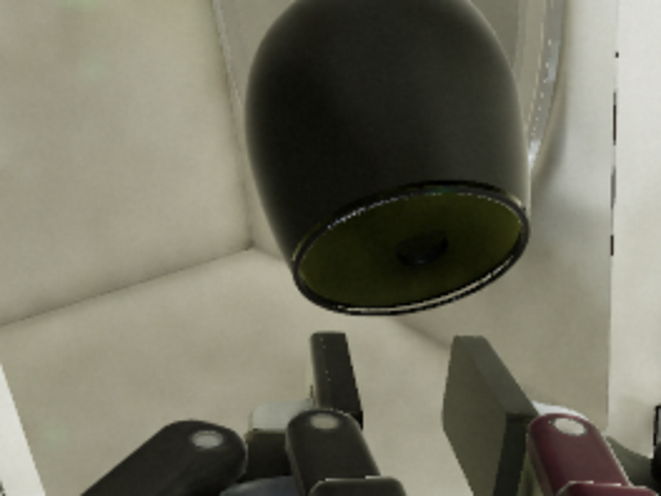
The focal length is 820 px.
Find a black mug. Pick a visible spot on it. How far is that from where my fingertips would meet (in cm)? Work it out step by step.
Where the fingertips would meet: pixel (392, 374), depth ≈ 17.5 cm
Black mug: pixel (394, 136), depth ≈ 26.0 cm
Forward = object depth - fingertip depth = 26.0 - 17.5 = 8.5 cm
Right of the fingertips ≈ 1.2 cm
Down from the fingertips ≈ -7.3 cm
Straight-line distance = √(forward² + right² + down²) = √(8.5² + 1.2² + (-7.3)²) = 11.3 cm
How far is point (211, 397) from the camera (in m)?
0.422
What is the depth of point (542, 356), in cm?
36.5
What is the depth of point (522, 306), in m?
0.366
